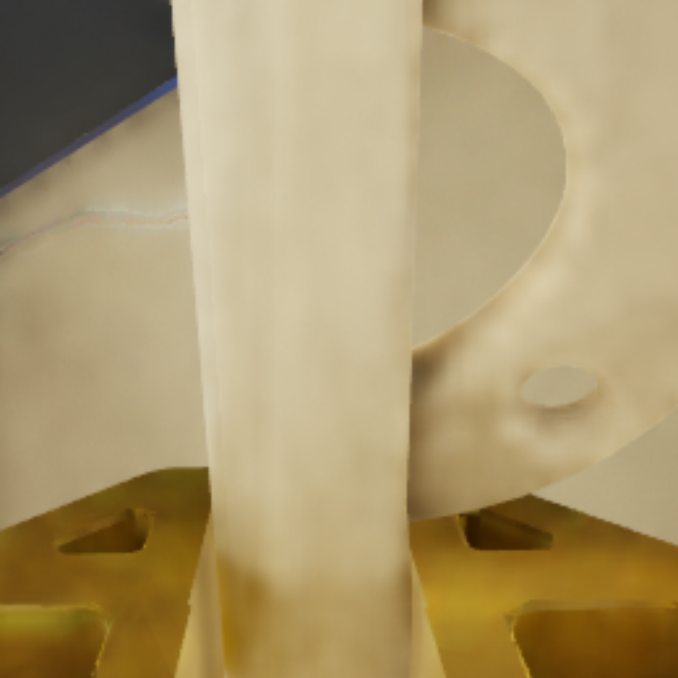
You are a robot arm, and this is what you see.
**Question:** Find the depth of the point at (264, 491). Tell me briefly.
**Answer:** The range from the camera to the point at (264, 491) is 2.9 in.

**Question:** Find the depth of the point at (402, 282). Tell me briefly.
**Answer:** The range from the camera to the point at (402, 282) is 2.5 in.

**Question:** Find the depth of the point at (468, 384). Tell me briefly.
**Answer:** The range from the camera to the point at (468, 384) is 2.8 in.

